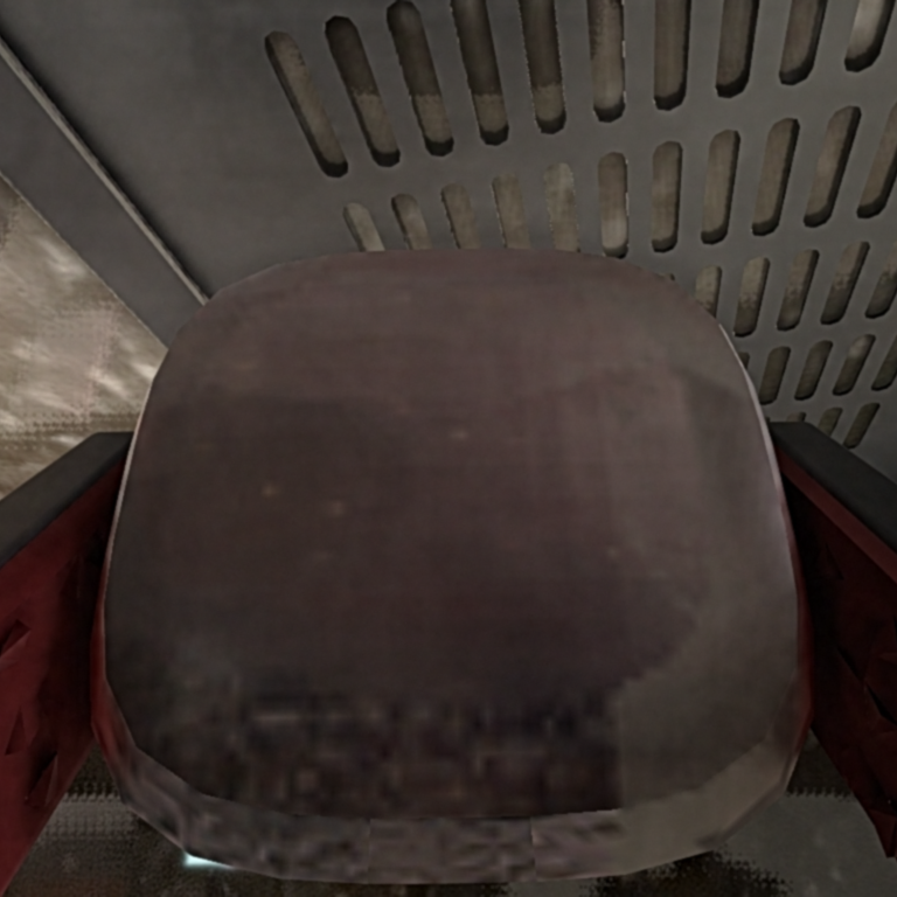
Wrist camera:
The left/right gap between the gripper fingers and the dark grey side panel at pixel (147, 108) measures 0.036 metres to the left.
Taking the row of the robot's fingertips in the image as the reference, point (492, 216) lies above it.
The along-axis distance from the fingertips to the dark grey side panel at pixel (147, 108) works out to 0.029 metres.
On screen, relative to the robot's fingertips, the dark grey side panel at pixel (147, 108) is higher.
